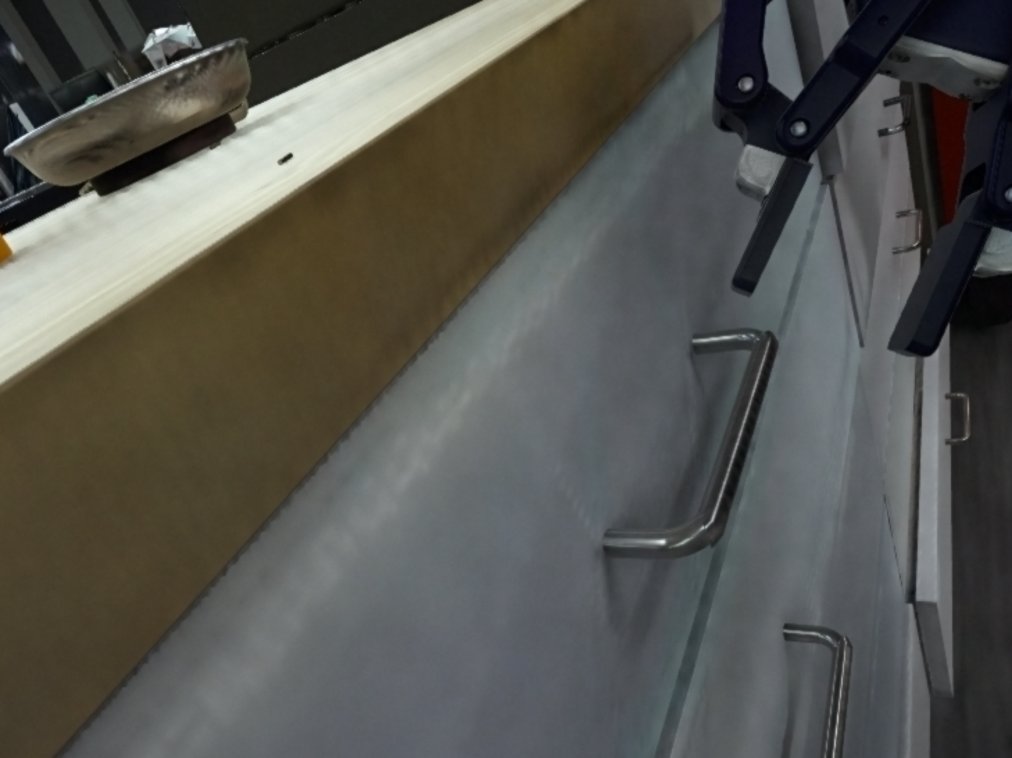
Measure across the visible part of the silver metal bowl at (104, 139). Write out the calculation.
Physical span ≈ 12.5 cm
Edges: (37, 177), (251, 76)
Span in pixels = √((251 − 37)² + (177 − 76)²) = 237 px
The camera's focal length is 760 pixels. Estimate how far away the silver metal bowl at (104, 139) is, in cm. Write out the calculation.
Distance from the camera = focal length × physical span ÷ span in pixels = 760 × 12.5 ÷ 237 = 40.1 cm
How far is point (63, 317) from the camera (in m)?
0.11
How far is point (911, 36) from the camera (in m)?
0.20
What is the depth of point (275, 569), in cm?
11.4
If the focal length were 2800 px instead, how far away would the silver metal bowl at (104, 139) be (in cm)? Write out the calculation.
Distance from the camera = focal length × physical span ÷ span in pixels = 2800 × 12.5 ÷ 237 = 147.7 cm
